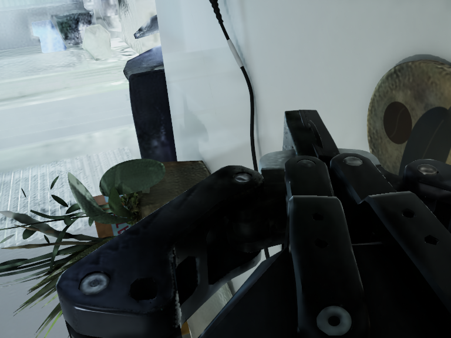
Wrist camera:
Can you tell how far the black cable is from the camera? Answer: 55.2 centimetres.
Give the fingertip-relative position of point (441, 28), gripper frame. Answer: 10.1 centimetres right; 1.2 centimetres up; 10.9 centimetres forward.
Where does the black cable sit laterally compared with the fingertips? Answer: 0.5 centimetres left.
